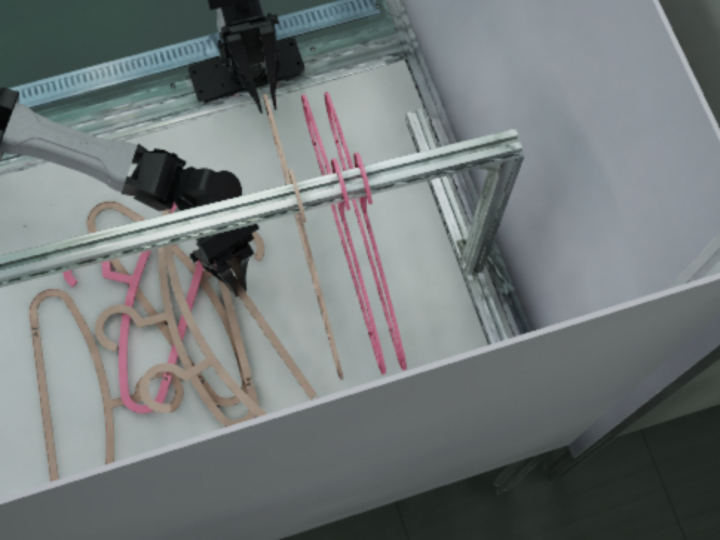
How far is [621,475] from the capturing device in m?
2.567

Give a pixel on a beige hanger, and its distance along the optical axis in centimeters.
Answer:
(186, 310), 179.8 centimeters

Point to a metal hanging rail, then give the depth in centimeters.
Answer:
[116, 247], 139.2 centimeters

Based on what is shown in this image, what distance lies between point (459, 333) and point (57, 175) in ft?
2.458

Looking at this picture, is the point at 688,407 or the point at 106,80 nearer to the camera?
the point at 688,407

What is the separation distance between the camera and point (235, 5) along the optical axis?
1573 mm

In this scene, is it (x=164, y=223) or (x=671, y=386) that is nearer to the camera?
(x=164, y=223)

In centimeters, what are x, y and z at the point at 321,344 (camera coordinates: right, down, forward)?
(-6.5, 12.6, 187.9)

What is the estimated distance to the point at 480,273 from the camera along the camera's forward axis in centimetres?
188.8

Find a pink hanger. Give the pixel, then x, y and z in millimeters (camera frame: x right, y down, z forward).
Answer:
(401, 355), at (56, 114, 1494)

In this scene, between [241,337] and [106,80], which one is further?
[106,80]

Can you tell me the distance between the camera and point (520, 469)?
2.185m

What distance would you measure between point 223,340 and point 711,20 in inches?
40.39

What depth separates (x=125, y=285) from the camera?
1.910 metres

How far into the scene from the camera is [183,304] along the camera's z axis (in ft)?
5.906

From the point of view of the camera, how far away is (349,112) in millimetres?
2011

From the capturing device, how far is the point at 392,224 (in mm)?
1946

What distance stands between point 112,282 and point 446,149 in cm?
73.5

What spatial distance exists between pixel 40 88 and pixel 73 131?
0.415 m

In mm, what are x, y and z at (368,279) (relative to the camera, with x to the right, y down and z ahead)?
(15, 17, 1915)
